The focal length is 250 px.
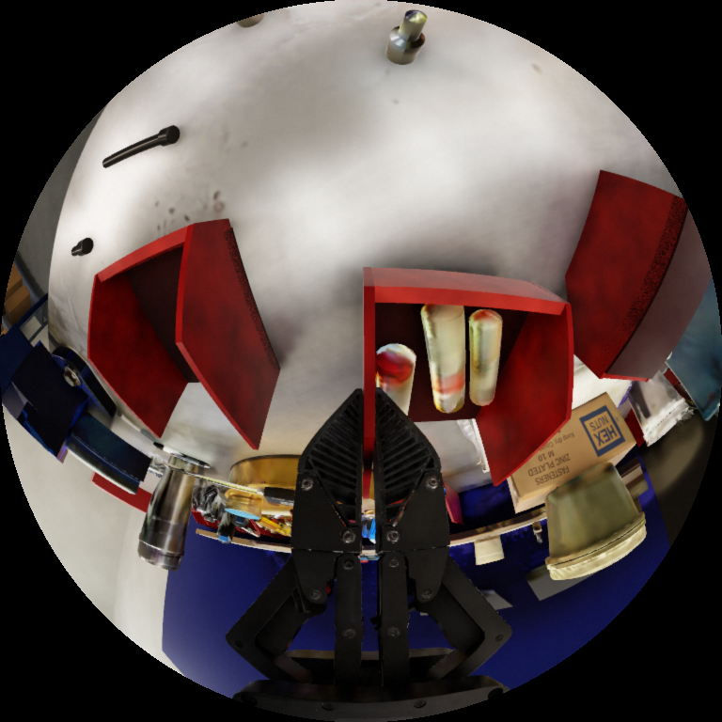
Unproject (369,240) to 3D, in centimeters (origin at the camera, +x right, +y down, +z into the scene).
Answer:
(0.5, -6.8, 12.8)

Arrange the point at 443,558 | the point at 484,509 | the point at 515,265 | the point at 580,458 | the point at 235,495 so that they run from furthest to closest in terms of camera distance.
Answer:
1. the point at 484,509
2. the point at 235,495
3. the point at 580,458
4. the point at 515,265
5. the point at 443,558

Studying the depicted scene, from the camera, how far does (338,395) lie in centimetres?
22.0

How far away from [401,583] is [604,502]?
244mm

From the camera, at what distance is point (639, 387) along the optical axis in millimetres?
200

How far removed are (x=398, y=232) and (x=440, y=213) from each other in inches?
1.05

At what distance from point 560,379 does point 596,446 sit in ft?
0.70

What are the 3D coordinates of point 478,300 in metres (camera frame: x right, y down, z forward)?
(0.047, -0.024, 0.091)

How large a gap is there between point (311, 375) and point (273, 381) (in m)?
0.04

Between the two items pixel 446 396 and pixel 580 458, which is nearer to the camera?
pixel 446 396

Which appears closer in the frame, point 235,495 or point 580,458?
point 580,458

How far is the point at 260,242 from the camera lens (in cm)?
12.6

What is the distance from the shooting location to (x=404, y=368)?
123 mm

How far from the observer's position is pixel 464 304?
93mm

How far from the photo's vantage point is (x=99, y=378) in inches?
8.43

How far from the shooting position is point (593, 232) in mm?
97

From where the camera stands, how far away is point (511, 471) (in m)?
0.13
